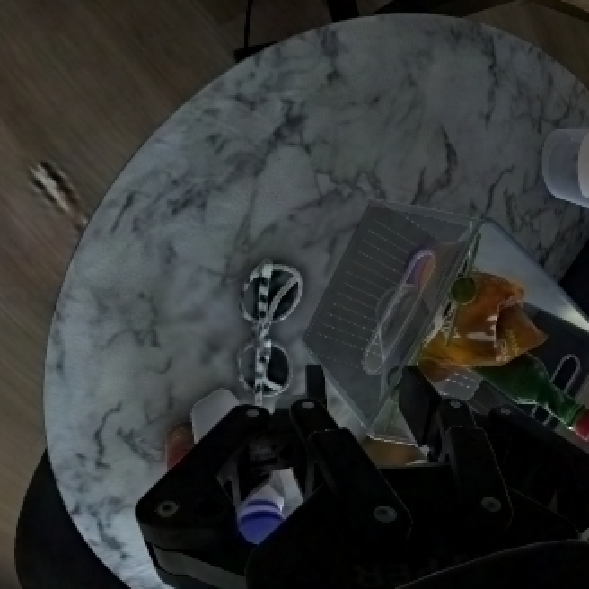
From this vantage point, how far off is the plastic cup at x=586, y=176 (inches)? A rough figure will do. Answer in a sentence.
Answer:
The range from the camera to the plastic cup at x=586, y=176 is 11 inches.
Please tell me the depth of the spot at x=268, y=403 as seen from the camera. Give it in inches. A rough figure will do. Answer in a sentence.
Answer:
Along the camera's viewing axis, the spot at x=268, y=403 is 13 inches out.
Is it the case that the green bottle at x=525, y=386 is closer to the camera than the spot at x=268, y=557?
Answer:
no
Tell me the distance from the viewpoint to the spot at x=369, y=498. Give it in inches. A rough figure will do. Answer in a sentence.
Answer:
The spot at x=369, y=498 sits 3 inches from the camera.
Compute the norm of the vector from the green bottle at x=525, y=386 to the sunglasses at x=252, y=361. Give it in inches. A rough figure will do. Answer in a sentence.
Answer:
In the real scene, the green bottle at x=525, y=386 and the sunglasses at x=252, y=361 are separated by 10 inches, point to point.
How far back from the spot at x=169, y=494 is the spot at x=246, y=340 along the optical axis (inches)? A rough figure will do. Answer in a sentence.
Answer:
The spot at x=246, y=340 is more remote from the camera than the spot at x=169, y=494 by 9 inches.
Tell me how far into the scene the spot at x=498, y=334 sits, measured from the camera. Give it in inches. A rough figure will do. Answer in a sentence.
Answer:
Looking through the camera, the spot at x=498, y=334 is about 11 inches away.
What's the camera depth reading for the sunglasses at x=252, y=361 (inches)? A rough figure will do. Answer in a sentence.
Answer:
In this image, the depth of the sunglasses at x=252, y=361 is roughly 12 inches.
